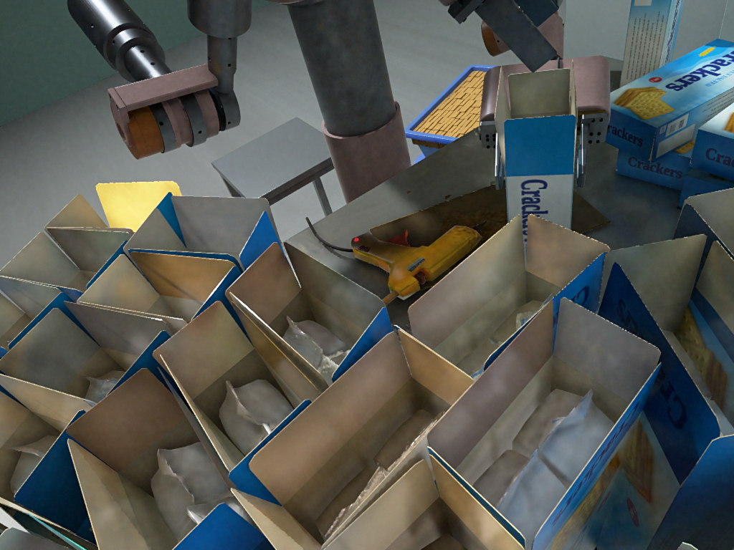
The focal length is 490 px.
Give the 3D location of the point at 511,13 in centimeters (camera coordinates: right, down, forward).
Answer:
(10.7, -19.4, 36.4)

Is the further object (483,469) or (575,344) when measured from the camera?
(483,469)

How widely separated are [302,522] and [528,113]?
430mm

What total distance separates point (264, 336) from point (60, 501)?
0.151 m

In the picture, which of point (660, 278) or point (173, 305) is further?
point (173, 305)

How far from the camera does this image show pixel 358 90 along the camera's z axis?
0.953 m

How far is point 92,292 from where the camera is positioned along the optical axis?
383 millimetres

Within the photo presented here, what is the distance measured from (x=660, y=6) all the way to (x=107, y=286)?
2.872 ft

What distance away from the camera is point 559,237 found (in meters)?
0.314

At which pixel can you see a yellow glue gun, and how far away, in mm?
(456,245), 700 mm

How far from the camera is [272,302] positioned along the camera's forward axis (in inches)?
14.92

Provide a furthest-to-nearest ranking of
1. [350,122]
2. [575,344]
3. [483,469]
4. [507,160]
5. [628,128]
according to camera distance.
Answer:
[350,122] > [628,128] > [507,160] > [483,469] > [575,344]

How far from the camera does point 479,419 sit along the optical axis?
26.8 cm

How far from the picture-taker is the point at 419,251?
27.88 inches

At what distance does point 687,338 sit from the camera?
32.2 centimetres

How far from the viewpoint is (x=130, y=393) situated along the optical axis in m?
0.308

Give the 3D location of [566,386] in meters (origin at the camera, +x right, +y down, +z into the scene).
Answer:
(0.130, 0.072, 0.320)

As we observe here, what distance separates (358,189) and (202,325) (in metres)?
0.816
